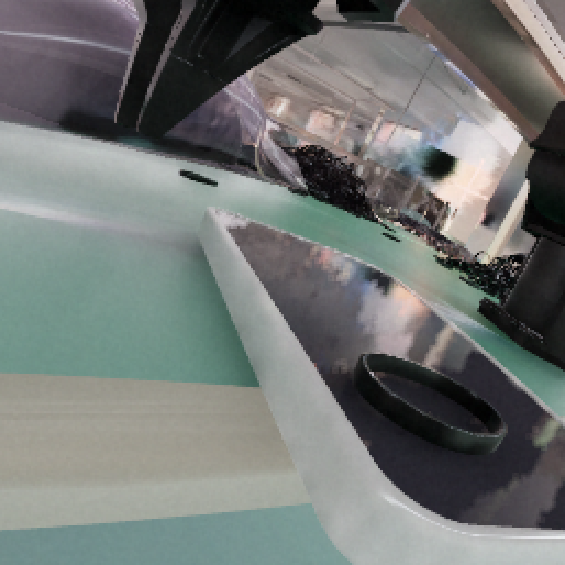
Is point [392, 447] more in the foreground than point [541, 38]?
yes

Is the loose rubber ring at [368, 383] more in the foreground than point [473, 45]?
yes

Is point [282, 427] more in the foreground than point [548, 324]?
yes

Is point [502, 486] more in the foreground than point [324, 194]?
yes

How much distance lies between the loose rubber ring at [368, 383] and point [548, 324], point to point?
24.2cm

